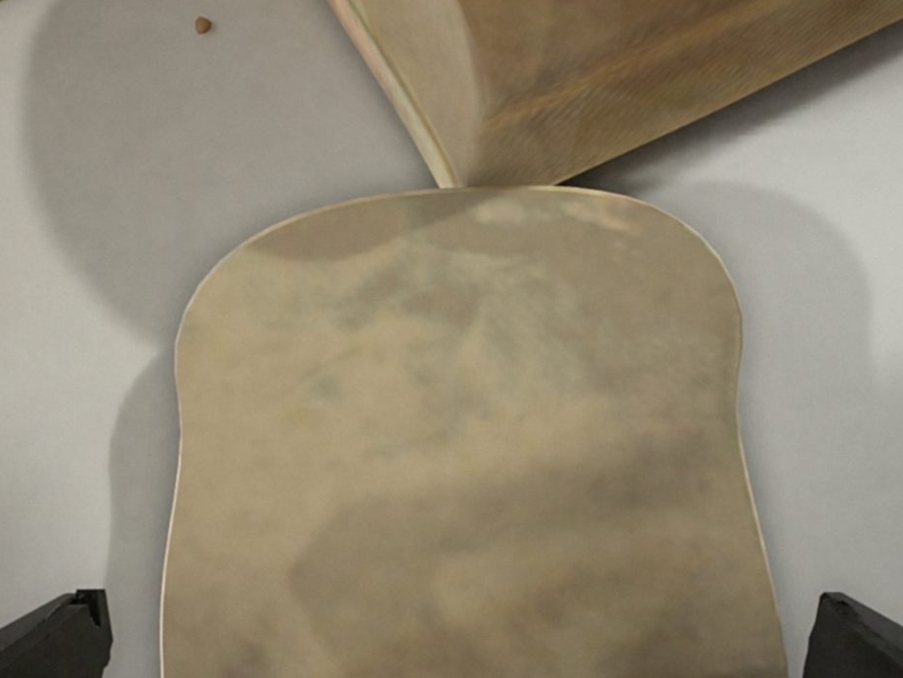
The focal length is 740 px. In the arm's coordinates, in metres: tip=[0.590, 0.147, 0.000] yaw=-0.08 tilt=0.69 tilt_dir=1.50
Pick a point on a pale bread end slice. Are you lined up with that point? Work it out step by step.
Pale bread end slice: pixel (441, 400)
Spot straight below the gripper: (458, 616)
Error right in the image ≈ -0.004 m
Error up in the image ≈ 0.034 m
Image right, in the arm's axes = (cos(yaw), sin(yaw)) = (cos(-0.08), sin(-0.08)) = (0.997, -0.080)
Image up, in the arm's axes = (-sin(yaw), cos(yaw)) = (0.080, 0.997)
Move = error right × image right + error up × image up = -0.004 × (0.997, -0.080) + 0.034 × (0.080, 0.997) = (-0.001, 0.034) m
Target = tip + move = (0.590, 0.147) + (-0.001, 0.034) = (0.589, 0.181) m
Distance to move = √((-0.001)² + 0.034²) = 0.034 m
Lined up (within 0.02 m)? 0.034 ≥ 0.02, so no
